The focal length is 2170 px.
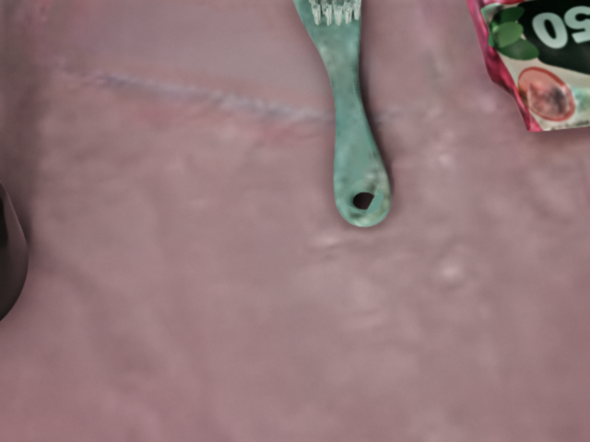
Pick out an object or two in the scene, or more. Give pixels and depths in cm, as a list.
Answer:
- green brush (355, 173): 91.4 cm

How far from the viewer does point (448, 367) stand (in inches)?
34.95

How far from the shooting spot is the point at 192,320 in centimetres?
90.1

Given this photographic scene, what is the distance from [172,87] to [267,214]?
2.92 inches

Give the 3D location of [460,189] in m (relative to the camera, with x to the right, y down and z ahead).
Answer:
(0.070, -0.013, 0.919)

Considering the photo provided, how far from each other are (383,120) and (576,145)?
83 mm

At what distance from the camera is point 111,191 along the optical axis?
3.040ft

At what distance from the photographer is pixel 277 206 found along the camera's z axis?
92.0 centimetres

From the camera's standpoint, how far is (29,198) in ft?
3.04

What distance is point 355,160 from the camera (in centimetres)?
91.6

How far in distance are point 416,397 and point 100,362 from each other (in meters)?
0.13

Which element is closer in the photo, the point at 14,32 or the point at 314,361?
the point at 314,361

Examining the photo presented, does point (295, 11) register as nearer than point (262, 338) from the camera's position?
No

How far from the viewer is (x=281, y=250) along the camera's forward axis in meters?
0.91

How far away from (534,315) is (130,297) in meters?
0.17

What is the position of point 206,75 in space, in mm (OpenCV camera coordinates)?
(-38, -64, 946)

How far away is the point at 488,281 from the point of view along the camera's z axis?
35.49 inches
